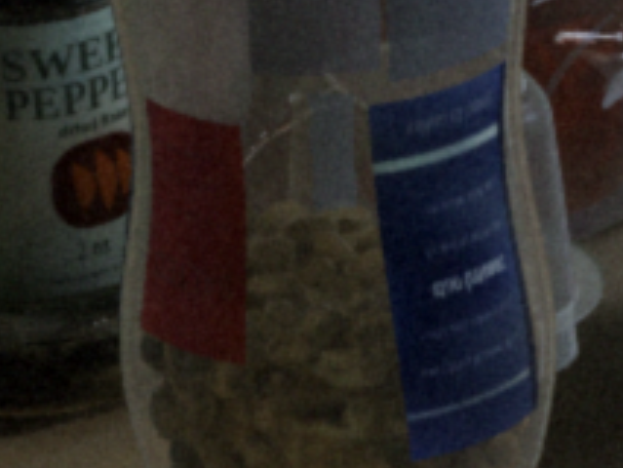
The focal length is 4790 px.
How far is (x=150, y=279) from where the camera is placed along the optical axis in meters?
0.886

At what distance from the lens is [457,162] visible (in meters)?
0.868

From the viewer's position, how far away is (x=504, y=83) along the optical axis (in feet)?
2.865

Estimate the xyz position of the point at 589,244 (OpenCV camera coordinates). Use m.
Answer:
(0.063, 0.002, 1.094)

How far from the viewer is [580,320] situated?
41.61 inches

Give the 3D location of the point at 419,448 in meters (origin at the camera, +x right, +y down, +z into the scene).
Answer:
(0.020, 0.039, 0.879)

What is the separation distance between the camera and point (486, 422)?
0.885 meters

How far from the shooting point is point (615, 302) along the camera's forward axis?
1.064 m

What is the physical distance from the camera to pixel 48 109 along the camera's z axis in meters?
1.007

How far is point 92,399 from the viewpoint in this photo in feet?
3.352

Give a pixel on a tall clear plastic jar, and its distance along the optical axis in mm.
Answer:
(282, 279), 868 mm
